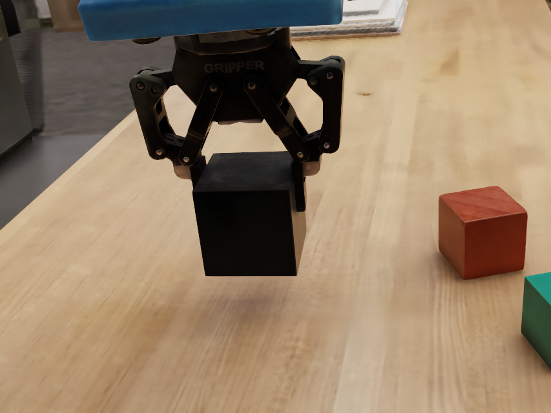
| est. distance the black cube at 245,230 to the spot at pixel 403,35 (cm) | 82.7 |
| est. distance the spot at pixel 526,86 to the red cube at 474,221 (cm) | 47.1 |
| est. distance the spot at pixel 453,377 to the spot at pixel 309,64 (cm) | 21.8 |
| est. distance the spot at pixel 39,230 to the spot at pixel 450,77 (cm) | 58.7 |
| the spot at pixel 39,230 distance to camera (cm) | 70.0 |
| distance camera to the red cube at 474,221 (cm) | 53.0 |
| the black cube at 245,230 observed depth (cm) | 49.2 |
